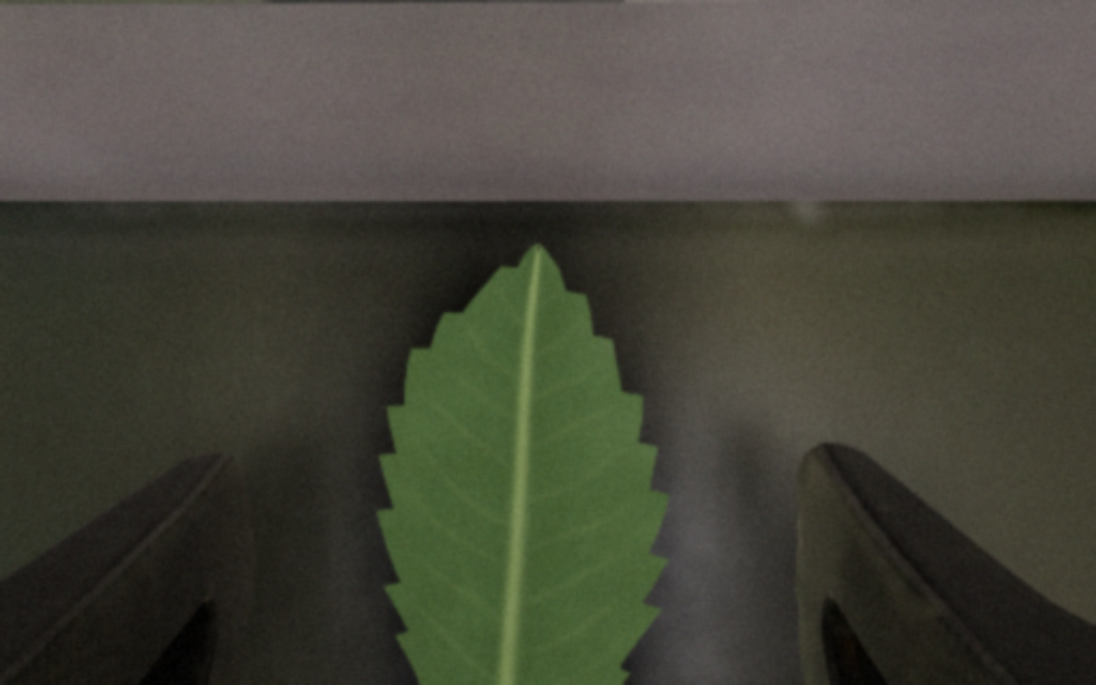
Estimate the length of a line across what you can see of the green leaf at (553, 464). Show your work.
Real span ≈ 3.6 cm
Edges: (381, 464), (654, 464)
Span in the image = 654 − 381 = 273 px
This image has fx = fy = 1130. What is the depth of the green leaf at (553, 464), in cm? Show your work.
Distance from the camera = focal length × real span / span in the image = 1130 × 3.6 / 273 = 14.9 cm
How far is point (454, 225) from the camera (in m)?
0.159
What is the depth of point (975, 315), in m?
0.157
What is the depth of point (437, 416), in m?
0.144
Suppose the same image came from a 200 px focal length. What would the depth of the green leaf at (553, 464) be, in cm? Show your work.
Distance from the camera = focal length × real span / span in the image = 200 × 3.6 / 273 = 2.6 cm
